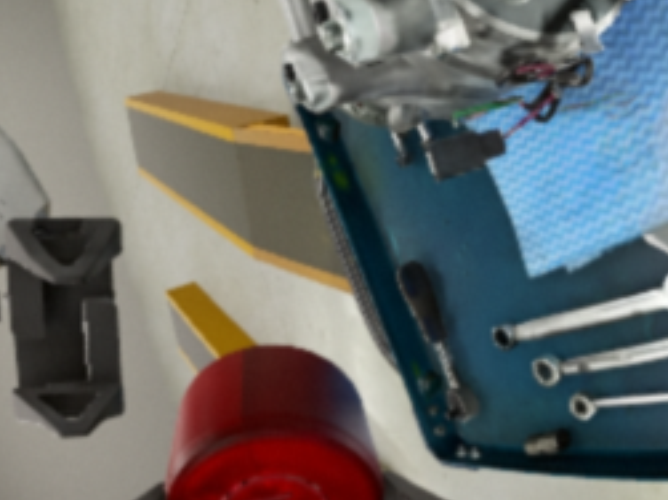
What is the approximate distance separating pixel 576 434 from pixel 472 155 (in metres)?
0.262

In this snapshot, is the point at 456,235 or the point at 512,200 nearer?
the point at 512,200

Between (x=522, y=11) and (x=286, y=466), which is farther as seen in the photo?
(x=522, y=11)

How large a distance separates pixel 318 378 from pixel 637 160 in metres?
0.219

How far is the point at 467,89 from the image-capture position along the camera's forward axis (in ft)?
0.772

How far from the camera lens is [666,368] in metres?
0.314

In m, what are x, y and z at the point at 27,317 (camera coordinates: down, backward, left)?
(0.045, -0.317, 0.175)

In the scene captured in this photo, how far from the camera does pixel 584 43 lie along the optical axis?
0.189m

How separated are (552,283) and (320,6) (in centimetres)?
27.0

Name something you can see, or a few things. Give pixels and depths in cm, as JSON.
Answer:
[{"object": "silver combination wrench", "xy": [560, 325], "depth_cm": 37.4}, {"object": "dark handled ratchet", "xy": [419, 299], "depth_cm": 48.1}]

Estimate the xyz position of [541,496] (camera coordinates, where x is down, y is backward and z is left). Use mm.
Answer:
(764, -1682, -639)

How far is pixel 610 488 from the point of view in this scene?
1.418 m

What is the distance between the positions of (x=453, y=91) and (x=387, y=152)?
9.81 inches

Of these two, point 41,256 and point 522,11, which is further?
point 41,256

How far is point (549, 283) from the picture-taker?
380 millimetres

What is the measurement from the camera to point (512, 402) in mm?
448

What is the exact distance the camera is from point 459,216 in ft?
1.439

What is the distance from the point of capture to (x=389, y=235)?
527 mm
